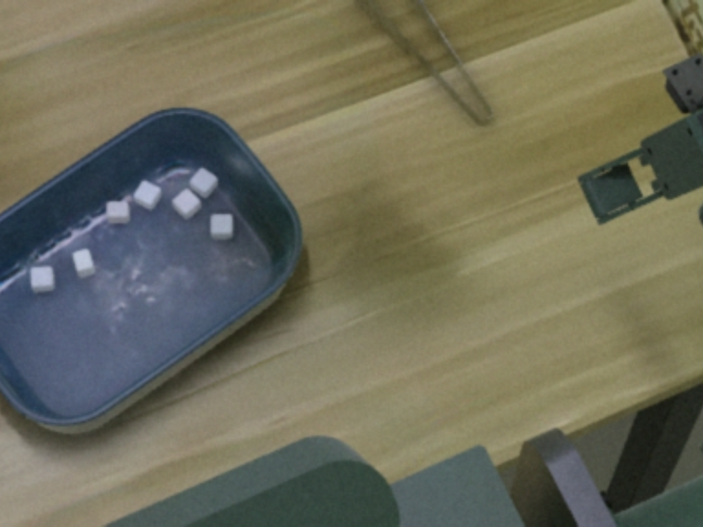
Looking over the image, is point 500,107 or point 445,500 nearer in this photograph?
point 445,500

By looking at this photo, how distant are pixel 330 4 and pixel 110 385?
35.0 cm

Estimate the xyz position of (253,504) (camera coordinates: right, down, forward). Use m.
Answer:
(-0.034, 0.084, 0.820)

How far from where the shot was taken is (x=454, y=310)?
1.72 metres

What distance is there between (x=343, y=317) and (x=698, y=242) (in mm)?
270

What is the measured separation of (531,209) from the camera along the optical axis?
175.3 centimetres

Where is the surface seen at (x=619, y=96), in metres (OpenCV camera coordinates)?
(0.204, -0.127, 1.789)

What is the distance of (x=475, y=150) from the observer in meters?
1.77

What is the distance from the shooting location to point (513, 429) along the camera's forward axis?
5.540 feet

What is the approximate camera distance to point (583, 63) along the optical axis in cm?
179.9

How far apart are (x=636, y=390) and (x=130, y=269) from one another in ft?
1.24

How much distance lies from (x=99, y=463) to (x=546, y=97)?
1.437 feet

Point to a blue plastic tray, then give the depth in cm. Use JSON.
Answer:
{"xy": [66, 379], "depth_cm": 169.6}

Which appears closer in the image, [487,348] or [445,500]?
[445,500]

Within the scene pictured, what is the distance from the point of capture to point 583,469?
1028 millimetres

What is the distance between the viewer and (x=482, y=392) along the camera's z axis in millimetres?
1699

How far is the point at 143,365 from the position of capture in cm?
170.1
